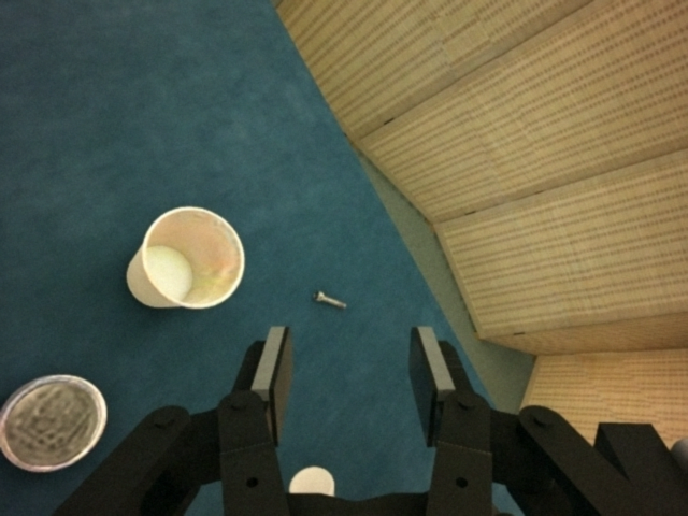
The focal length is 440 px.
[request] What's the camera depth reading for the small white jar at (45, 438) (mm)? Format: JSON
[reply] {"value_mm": 285}
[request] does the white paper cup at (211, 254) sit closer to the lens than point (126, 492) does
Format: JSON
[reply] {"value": false}
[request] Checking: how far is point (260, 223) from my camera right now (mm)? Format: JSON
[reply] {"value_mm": 459}
